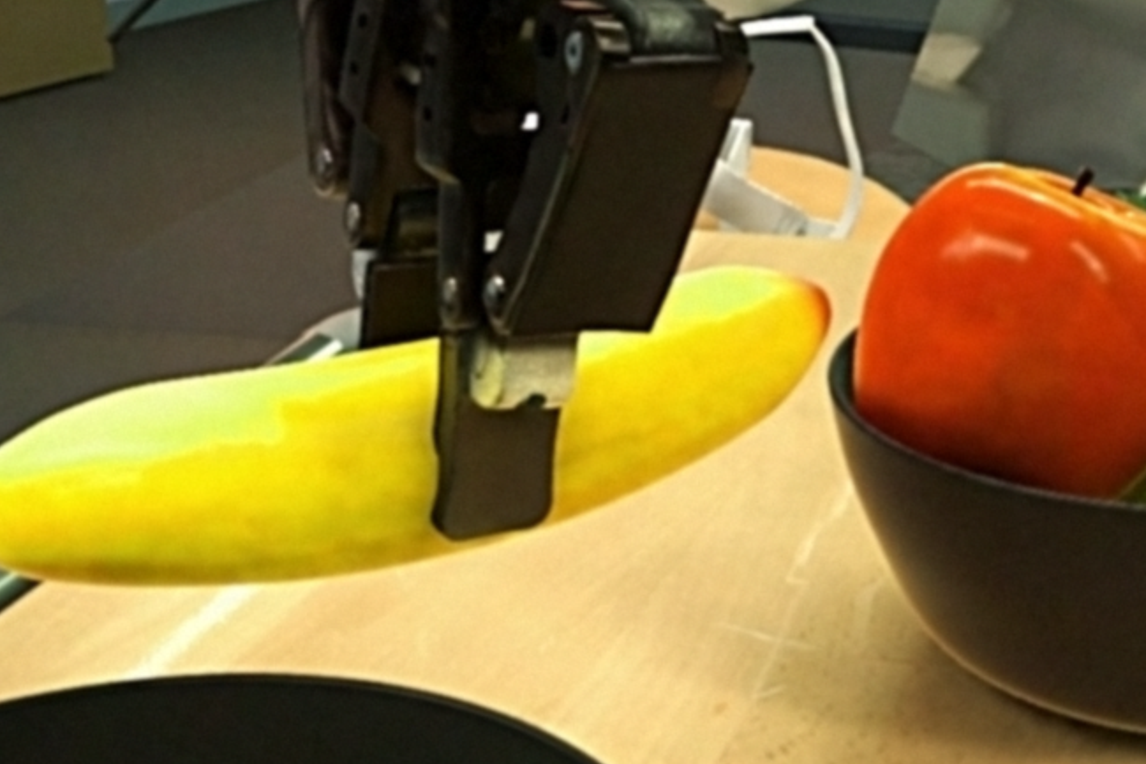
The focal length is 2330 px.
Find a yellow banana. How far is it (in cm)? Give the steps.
Pixel: (140, 487)
Edges: (355, 352), (399, 566)
Apparent span = √((399 − 355)² + (566 − 352)²) = 218 px
Actual span ≈ 3.8 cm
Depth = focal length × actual span / apparent span = 2330 × 3.8 / 218 = 40.6 cm
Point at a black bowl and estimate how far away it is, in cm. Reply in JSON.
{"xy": [1079, 634], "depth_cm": 47.5}
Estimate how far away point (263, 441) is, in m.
0.392
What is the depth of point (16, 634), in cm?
57.5
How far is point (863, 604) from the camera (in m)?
0.570
